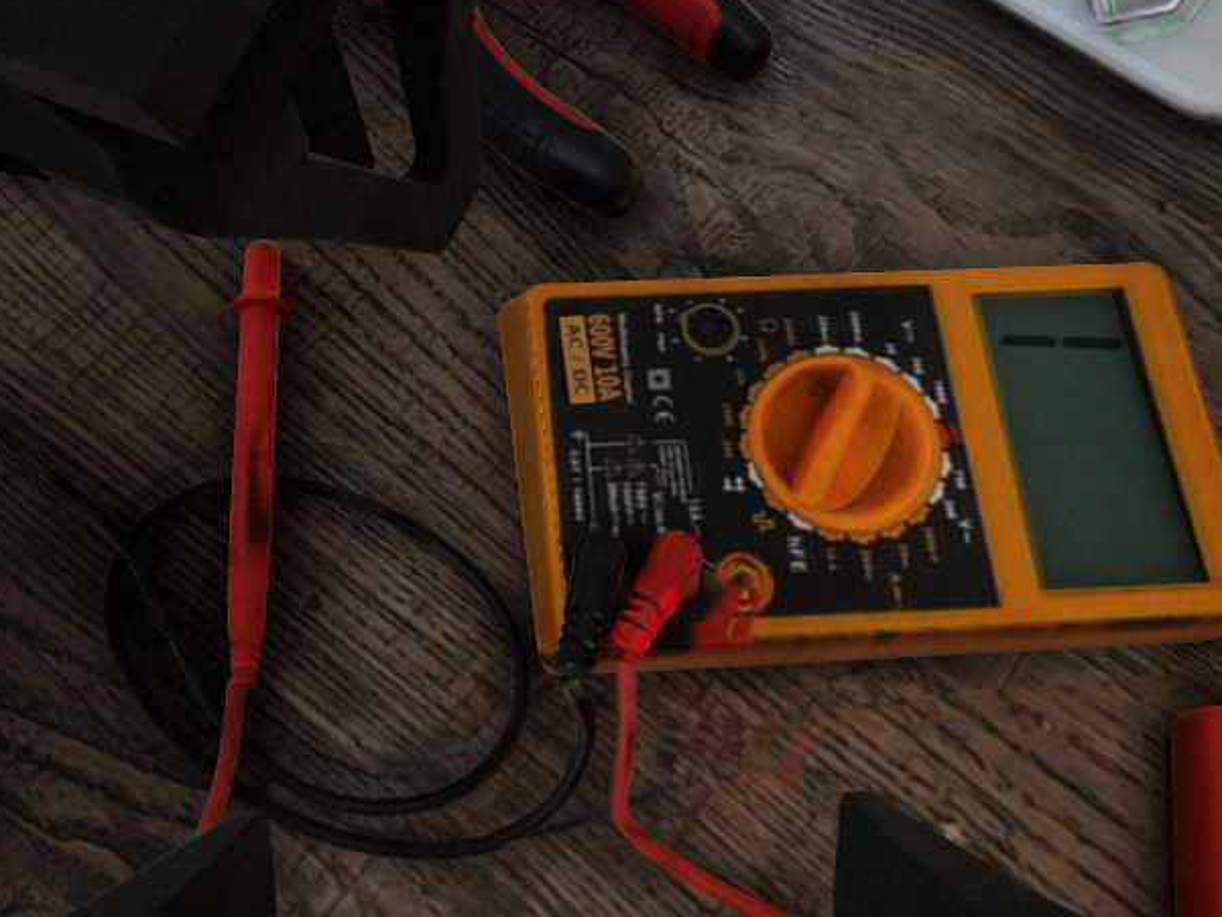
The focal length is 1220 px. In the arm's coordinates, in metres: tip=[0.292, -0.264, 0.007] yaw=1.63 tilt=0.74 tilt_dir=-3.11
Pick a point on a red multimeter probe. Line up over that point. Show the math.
Red multimeter probe: pixel (251, 515)
Going straight down, the gripper lands at: (550, 903)
Offset right in the picture: about -0.055 m
Offset up in the picture: about 0.066 m
Picture right, in the arm's axes = (cos(yaw), sin(yaw)) = (cos(1.63), sin(1.63)) = (-0.059, 0.998)
Picture up, in the arm's axes = (-sin(yaw), cos(yaw)) = (-0.998, -0.059)
Move = offset right * picture right + offset up * picture up = -0.055 * (-0.059, 0.998) + 0.066 * (-0.998, -0.059) = (-0.063, -0.059) m
Goal = tip + move = (0.292, -0.264) + (-0.063, -0.059) = (0.229, -0.323) m
Length of the move = sqrt((-0.063)^2 + (-0.059)^2) = 0.086 m
Lined up already (within 0.02 m)? 0.086 >= 0.02, so no
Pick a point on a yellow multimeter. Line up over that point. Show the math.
Yellow multimeter: pixel (1092, 497)
Going straight down, the gripper lands at: (550, 903)
Offset right in the picture: about 0.097 m
Offset up in the picture: about 0.067 m
Picture right, in the arm's axes = (cos(yaw), sin(yaw)) = (cos(1.63), sin(1.63)) = (-0.059, 0.998)
Picture up, in the arm's axes = (-sin(yaw), cos(yaw)) = (-0.998, -0.059)
Move = offset right * picture right + offset up * picture up = 0.097 * (-0.059, 0.998) + 0.067 * (-0.998, -0.059) = (-0.073, 0.093) m
Goal = tip + move = (0.292, -0.264) + (-0.073, 0.093) = (0.219, -0.171) m
Length of the move = sqrt((-0.073)^2 + 0.093^2) = 0.118 m
Lined up already (within 0.02 m)? 0.118 >= 0.02, so no
